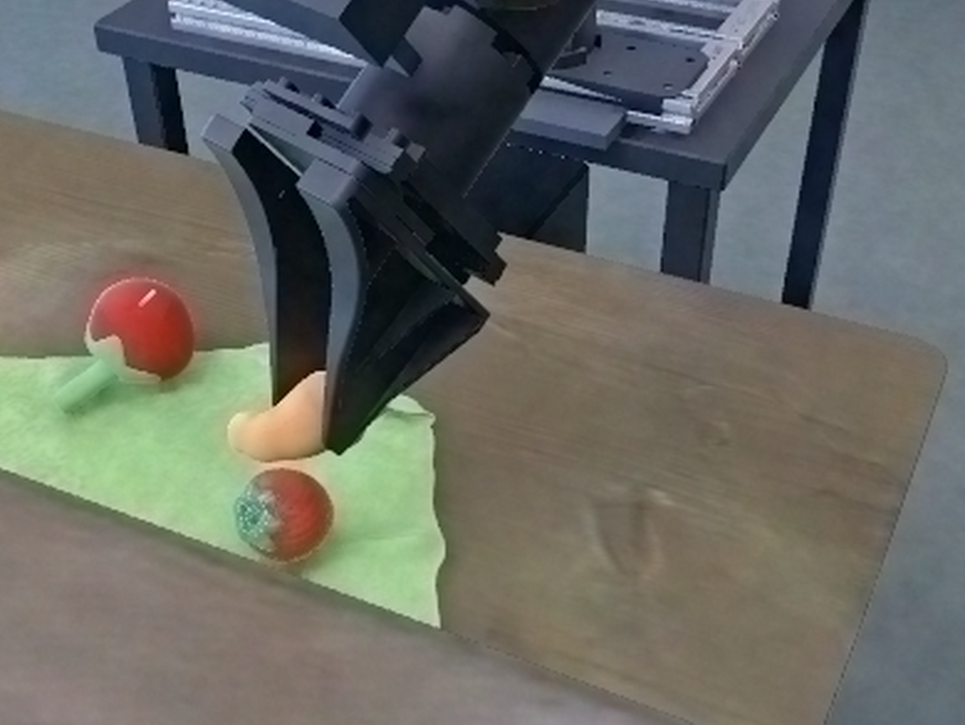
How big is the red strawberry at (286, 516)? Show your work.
Physical size ≈ 4.1 cm
Opposite edges: (242, 487), (323, 541)
Apparent size = √((323 - 242)² + (541 - 487)²) = 97 px
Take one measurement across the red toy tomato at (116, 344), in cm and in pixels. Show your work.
Physical size ≈ 4.3 cm
Opposite edges: (100, 296), (129, 383)
Apparent size = √((129 - 100)² + (383 - 296)²) = 92 px
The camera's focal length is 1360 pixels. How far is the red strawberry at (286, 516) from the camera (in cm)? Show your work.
Distance = focal length × physical size / apparent size = 1360 × 4.1 / 97 = 57.5 cm
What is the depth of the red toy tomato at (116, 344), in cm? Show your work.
Distance = focal length × physical size / apparent size = 1360 × 4.3 / 92 = 63.6 cm
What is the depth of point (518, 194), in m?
1.290
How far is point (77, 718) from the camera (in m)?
0.368
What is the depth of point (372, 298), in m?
0.496
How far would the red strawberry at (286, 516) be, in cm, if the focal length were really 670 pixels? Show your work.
Distance = focal length × physical size / apparent size = 670 × 4.1 / 97 = 28.3 cm
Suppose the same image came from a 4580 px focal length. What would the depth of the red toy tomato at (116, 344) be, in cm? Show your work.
Distance = focal length × physical size / apparent size = 4580 × 4.3 / 92 = 214.1 cm
